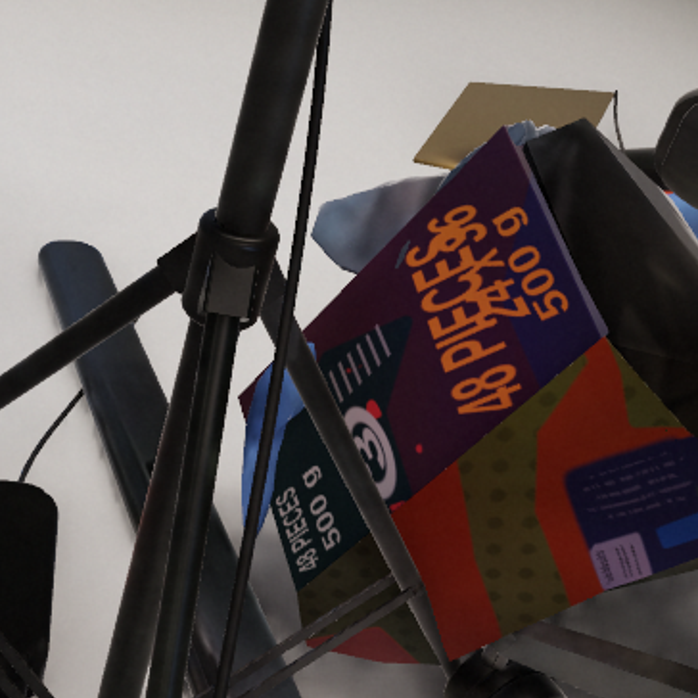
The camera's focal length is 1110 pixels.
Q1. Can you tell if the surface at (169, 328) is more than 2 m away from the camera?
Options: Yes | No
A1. No

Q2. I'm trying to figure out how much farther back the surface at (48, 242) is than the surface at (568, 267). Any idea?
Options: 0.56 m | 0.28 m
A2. 0.56 m

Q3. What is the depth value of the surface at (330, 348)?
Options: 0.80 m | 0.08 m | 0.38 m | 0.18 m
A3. 0.80 m

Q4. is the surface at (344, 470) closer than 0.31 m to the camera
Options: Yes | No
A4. No

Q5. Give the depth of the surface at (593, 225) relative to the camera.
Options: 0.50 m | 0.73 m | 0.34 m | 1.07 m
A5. 0.73 m

